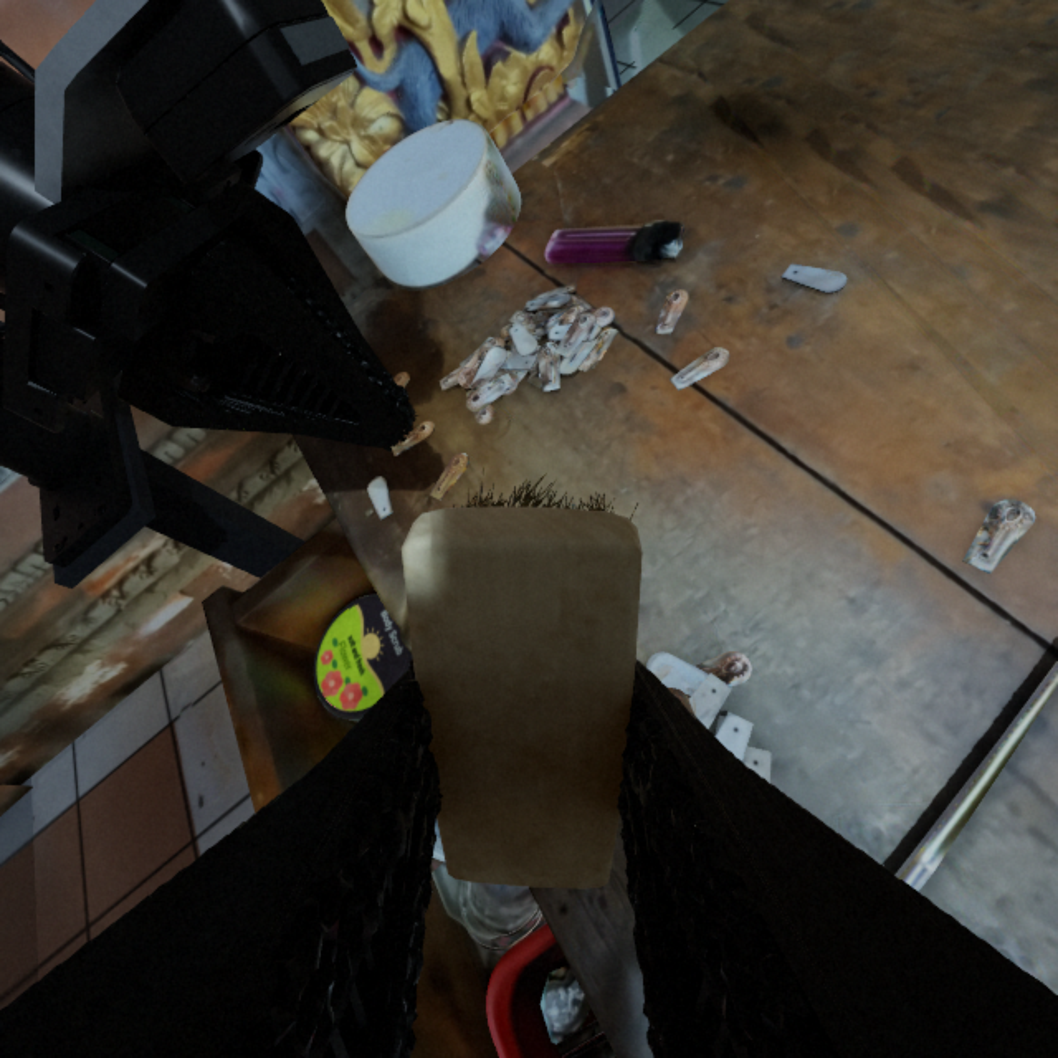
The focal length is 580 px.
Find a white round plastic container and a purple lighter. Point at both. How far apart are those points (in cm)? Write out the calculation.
White round plastic container: pixel (453, 209), depth ≈ 33.4 cm
Purple lighter: pixel (584, 243), depth ≈ 32.3 cm
Difference across the image ≈ 7.9 cm
Depth difference = 33.4 − 32.3 = 1.1 cm
Total distance = √(difference across the image² + depth difference²) = √(7.9² + 1.1²) = 8.0 cm
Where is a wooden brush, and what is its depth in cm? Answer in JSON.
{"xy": [534, 797], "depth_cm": 9.3}
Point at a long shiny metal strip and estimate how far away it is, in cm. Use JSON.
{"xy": [971, 792], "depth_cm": 16.3}
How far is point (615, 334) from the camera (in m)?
0.30
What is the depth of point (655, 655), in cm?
21.7
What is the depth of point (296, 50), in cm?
12.0
